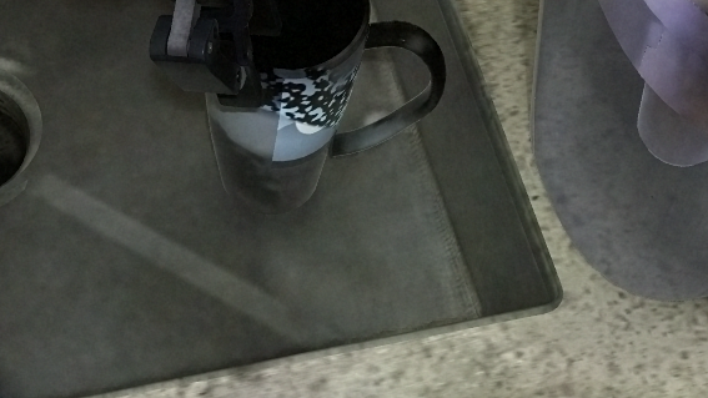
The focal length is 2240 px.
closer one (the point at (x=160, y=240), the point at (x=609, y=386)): The point at (x=609, y=386)
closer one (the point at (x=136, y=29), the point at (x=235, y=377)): The point at (x=235, y=377)
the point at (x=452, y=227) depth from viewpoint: 4.2 ft
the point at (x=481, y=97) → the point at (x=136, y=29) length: 0.9 ft
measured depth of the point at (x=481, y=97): 3.8 ft
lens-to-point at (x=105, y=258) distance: 4.1 ft
